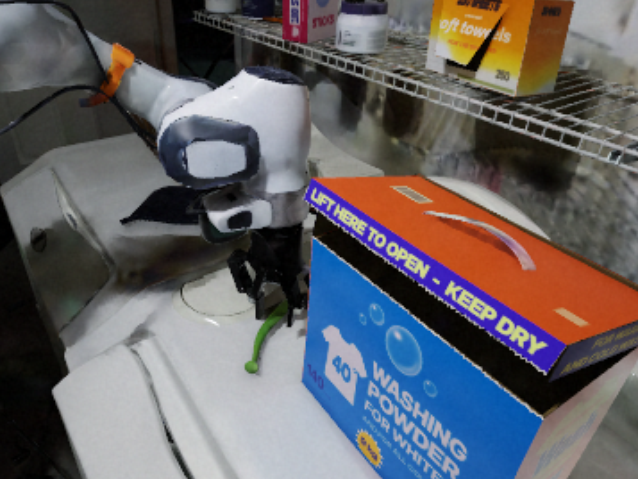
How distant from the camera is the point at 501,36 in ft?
2.413

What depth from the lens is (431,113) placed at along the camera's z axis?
4.046 feet

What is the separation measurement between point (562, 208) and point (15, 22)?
0.988 metres

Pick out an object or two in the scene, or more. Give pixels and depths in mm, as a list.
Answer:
- orange box [503, 50]: 738 mm
- detergent box [436, 358]: 439 mm

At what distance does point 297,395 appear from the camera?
0.663 metres

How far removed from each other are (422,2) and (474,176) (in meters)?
0.410

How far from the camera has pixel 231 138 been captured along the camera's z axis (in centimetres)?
53.3

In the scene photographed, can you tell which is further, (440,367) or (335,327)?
(335,327)

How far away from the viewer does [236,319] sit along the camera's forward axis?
77.6 centimetres

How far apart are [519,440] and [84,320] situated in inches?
28.13

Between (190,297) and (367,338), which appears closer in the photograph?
(367,338)

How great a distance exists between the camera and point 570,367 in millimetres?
353

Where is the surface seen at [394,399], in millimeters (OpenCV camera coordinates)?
(75, 161, 510)

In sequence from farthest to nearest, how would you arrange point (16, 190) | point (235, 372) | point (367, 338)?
1. point (16, 190)
2. point (235, 372)
3. point (367, 338)

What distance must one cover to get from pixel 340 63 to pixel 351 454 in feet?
3.605

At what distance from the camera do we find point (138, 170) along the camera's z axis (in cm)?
121.4

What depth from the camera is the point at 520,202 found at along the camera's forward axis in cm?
112.1

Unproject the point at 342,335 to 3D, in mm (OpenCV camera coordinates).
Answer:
(26, 106, 561)
